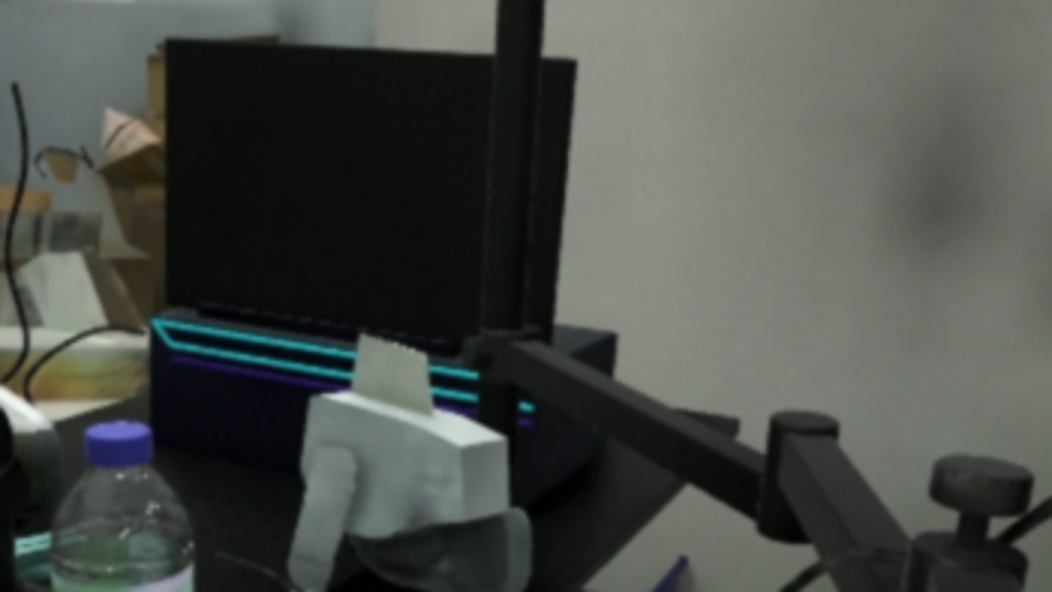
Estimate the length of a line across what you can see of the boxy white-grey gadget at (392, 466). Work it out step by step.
Real span ~ 13.9 cm
Endpoints: (301, 462), (507, 473)
Span in pixels = sqrt((507 - 301)**2 + (473 - 462)**2) = 206 px
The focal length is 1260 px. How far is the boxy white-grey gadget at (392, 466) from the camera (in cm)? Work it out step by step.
Distance = focal length * real span / span in pixels = 1260 * 13.9 / 206 = 85.0 cm
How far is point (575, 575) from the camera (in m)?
0.944
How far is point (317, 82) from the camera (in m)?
1.069
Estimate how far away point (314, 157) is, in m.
1.088
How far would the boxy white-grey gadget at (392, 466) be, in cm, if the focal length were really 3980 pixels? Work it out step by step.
Distance = focal length * real span / span in pixels = 3980 * 13.9 / 206 = 268.6 cm
